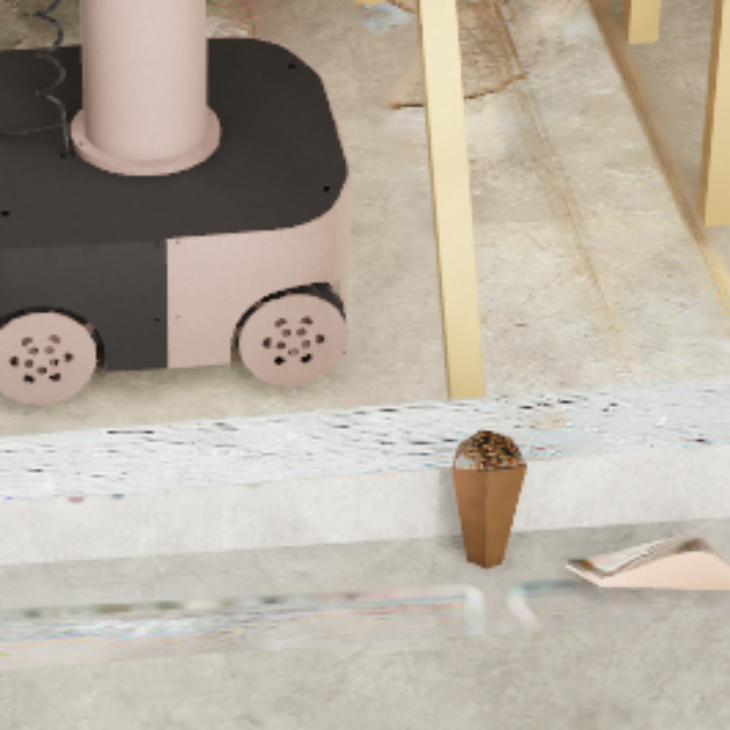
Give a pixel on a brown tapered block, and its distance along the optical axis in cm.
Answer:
[476, 484], 341.8 cm

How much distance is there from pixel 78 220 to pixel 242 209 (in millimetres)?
204

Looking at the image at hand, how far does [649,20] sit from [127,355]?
46.16 inches

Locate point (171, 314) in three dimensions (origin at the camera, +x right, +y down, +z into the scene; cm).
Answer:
(-23.9, -6.3, 427.2)

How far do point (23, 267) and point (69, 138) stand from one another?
0.262 m

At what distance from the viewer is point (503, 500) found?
3431 millimetres

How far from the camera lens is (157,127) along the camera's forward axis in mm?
4312

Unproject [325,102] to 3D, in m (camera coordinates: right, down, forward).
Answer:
(-0.051, -0.340, 4.484)

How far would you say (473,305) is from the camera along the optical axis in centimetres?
395.6

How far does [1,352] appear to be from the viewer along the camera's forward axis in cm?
426.8

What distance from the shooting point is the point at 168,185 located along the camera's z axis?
4.312m

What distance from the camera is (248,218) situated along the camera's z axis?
4.253m

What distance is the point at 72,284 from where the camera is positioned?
4227 mm

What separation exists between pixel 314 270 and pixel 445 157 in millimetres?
453

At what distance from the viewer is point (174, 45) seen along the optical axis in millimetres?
4255
